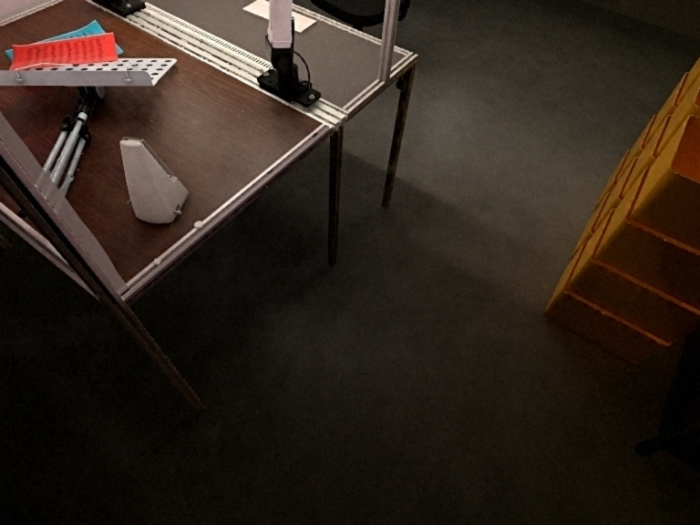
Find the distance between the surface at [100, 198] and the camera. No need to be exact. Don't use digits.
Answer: three feet
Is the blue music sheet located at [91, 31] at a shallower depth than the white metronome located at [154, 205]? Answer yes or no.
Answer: no
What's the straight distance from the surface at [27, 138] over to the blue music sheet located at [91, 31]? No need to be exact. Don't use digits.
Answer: two feet
